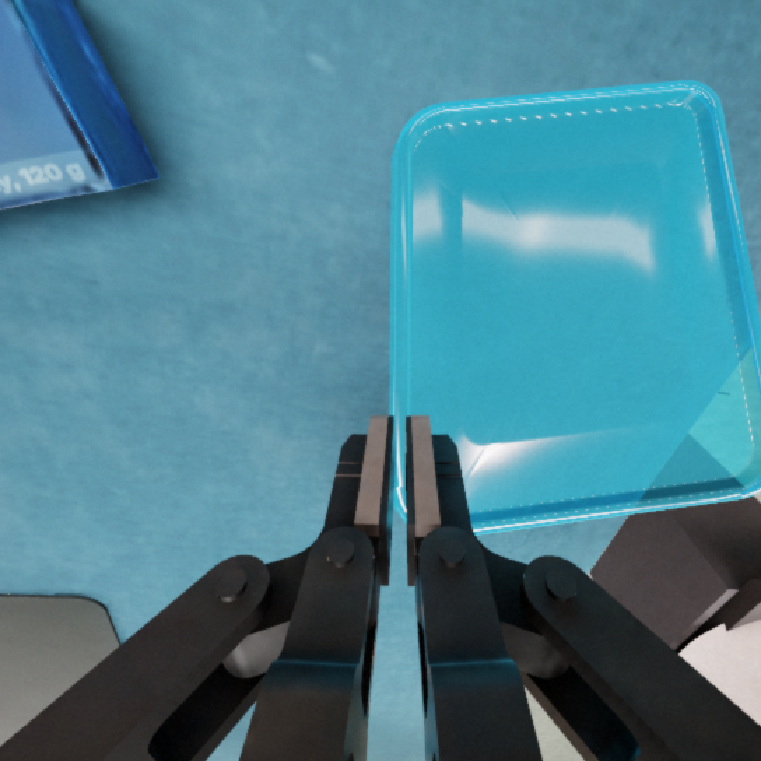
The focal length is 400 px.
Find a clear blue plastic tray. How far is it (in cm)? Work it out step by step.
Pixel: (614, 245)
Endpoints: (540, 93), (593, 518)
Apparent size = √((593 − 540)² + (518 − 93)²) = 428 px
Actual size ≈ 13.6 cm
Distance from the camera = focal length × actual size ÷ apparent size = 400 × 13.6 ÷ 428 = 12.7 cm
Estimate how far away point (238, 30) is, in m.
0.131
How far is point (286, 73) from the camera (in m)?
0.137
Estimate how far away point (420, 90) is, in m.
0.142
